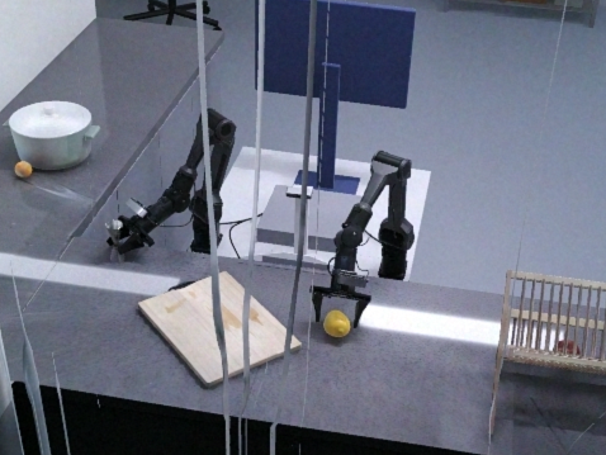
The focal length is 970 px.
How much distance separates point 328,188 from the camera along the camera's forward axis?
3320mm

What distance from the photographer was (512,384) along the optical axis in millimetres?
2393

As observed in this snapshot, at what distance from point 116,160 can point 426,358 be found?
1355mm

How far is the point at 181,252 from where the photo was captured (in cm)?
283.1

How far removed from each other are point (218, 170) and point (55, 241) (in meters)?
0.52

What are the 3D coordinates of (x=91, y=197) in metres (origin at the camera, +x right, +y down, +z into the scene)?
(-0.662, -0.095, 3.071)

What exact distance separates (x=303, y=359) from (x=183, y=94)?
1633mm

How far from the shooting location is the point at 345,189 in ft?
10.89

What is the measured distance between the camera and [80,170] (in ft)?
10.52

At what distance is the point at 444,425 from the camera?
2269 mm

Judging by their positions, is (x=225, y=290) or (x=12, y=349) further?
(x=225, y=290)

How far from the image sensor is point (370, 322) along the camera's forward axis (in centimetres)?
258.4

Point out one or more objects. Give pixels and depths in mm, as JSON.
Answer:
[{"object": "dish rack", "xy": [519, 351], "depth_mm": 2092}, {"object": "pot lid", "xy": [61, 113], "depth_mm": 3200}]

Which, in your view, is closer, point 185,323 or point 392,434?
point 392,434

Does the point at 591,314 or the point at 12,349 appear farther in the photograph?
the point at 591,314

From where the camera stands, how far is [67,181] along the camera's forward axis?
3.14m

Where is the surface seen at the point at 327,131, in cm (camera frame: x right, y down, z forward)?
(8.2, -31.7, 320.0)

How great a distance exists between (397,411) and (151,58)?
7.114ft
